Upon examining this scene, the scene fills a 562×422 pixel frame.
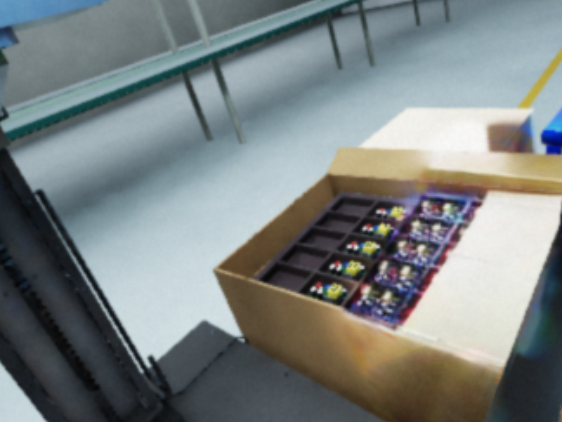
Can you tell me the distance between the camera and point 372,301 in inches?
30.99

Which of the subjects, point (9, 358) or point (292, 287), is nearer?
point (9, 358)

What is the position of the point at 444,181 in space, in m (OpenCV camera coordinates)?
(0.370, -0.068, 0.934)

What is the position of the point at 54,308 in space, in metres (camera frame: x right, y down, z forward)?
(-0.346, 0.145, 0.725)

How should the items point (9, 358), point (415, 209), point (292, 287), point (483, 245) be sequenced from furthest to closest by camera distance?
1. point (415, 209)
2. point (292, 287)
3. point (483, 245)
4. point (9, 358)

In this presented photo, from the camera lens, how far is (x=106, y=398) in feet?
2.669

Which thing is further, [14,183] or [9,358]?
[9,358]

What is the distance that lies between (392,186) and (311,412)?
52.0 centimetres

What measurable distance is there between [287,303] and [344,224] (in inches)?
11.83

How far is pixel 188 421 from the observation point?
0.861 metres

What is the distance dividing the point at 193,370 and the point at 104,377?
0.672ft

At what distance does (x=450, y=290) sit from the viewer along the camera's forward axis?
70.8cm

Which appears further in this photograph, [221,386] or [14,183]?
[221,386]

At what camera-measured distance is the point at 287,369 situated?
885 mm

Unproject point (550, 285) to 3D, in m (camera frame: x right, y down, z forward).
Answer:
(0.233, 0.064, 0.360)

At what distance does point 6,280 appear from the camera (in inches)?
26.43

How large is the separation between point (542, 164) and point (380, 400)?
551 millimetres

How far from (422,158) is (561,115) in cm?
64.1

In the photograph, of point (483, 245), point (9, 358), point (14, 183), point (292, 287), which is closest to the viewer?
point (14, 183)

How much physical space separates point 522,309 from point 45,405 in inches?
28.42

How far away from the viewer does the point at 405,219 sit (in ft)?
3.073

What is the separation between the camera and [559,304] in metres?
0.342

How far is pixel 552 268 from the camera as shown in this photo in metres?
0.375
